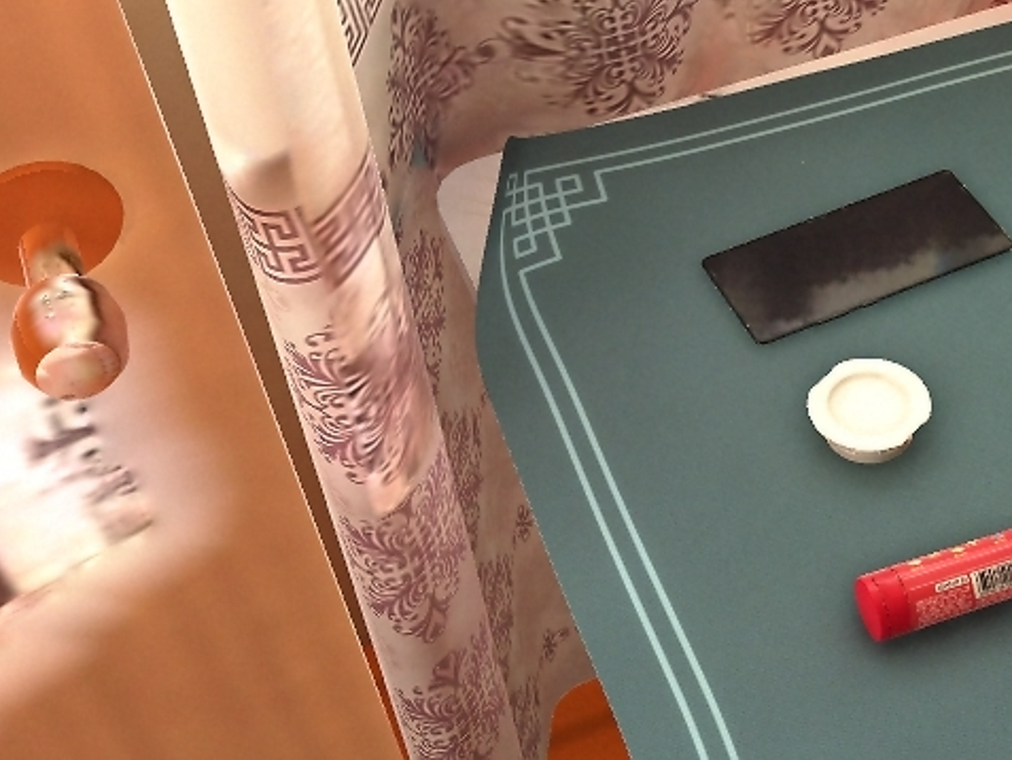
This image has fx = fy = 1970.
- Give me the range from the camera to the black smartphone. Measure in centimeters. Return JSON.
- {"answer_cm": 119.9}
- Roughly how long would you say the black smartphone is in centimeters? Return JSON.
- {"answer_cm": 17.7}
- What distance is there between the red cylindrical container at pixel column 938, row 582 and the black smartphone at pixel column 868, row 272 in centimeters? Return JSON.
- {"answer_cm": 25.5}
